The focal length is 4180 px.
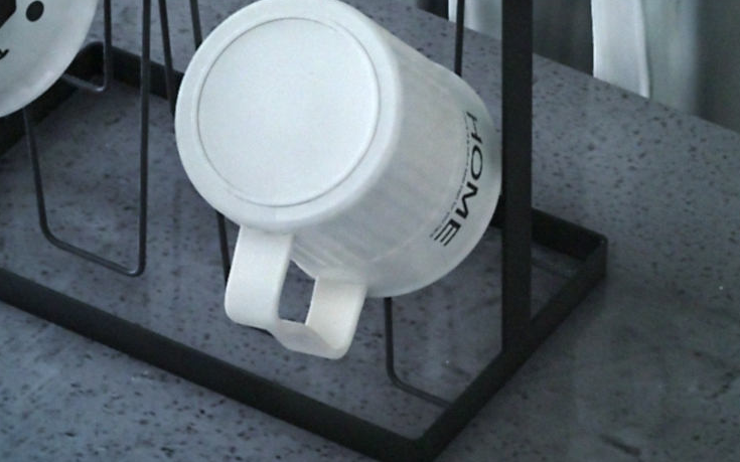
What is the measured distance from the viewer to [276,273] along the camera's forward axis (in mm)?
1298

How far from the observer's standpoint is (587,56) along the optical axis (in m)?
1.645

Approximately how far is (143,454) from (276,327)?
4.60 inches

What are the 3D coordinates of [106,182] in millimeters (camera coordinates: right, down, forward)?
(-96, -18, 1515)

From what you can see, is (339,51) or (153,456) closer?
(339,51)

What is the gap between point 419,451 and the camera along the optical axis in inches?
54.49

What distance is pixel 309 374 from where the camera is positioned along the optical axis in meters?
1.431

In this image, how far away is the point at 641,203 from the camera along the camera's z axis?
4.928 ft

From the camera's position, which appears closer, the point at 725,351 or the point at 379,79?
the point at 379,79

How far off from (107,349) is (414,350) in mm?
106

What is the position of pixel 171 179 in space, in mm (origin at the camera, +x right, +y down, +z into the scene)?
(-72, -19, 1516)

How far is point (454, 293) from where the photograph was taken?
146.4 centimetres

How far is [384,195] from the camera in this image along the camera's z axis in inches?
51.07

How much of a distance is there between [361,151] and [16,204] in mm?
253

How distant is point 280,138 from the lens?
1296 millimetres

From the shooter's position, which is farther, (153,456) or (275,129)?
(153,456)

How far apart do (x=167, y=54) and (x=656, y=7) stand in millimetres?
179
